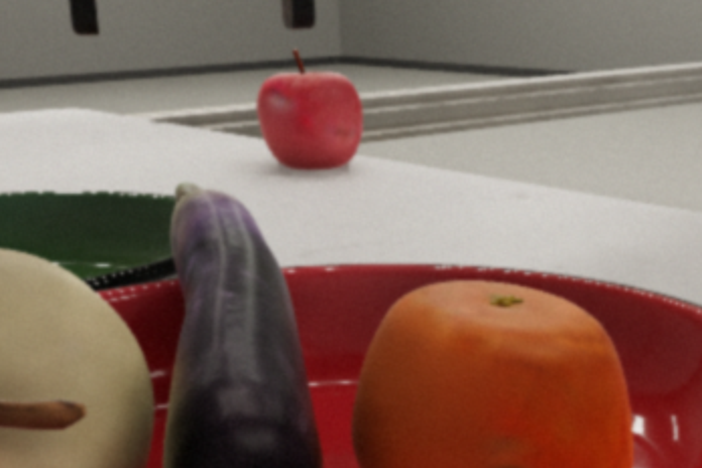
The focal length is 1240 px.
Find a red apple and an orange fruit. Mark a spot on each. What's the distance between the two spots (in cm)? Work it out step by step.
Red apple: pixel (317, 109), depth ≈ 82.0 cm
Orange fruit: pixel (481, 432), depth ≈ 25.9 cm
Gap in the image plane ≈ 22.9 cm
Depth gap = 82.0 - 25.9 = 56.1 cm
Distance = √(gap in the image plane² + depth gap²) = √(22.9² + 56.1²) = 60.6 cm
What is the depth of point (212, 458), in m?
0.24
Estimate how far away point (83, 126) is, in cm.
113.0
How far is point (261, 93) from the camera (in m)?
0.84
